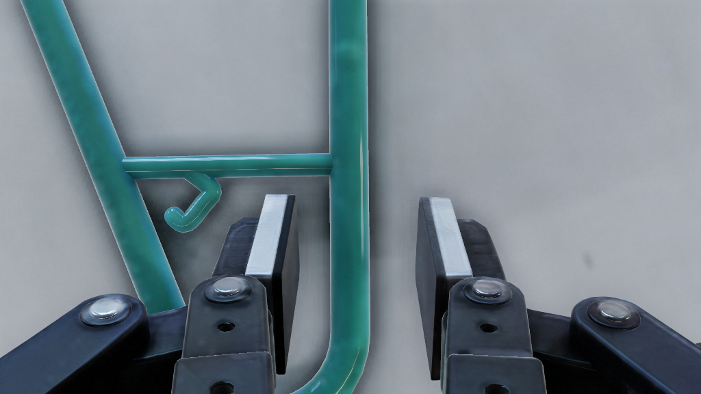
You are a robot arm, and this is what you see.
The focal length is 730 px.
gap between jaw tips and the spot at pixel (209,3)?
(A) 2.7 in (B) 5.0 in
(A)

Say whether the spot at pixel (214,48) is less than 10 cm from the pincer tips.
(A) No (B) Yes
(B)

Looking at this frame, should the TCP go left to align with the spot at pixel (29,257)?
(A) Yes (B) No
(A)

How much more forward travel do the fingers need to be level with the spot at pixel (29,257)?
0.3 in.

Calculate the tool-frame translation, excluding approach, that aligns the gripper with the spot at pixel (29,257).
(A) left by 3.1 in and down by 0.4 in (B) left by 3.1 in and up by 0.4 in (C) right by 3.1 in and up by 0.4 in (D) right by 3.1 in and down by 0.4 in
(A)

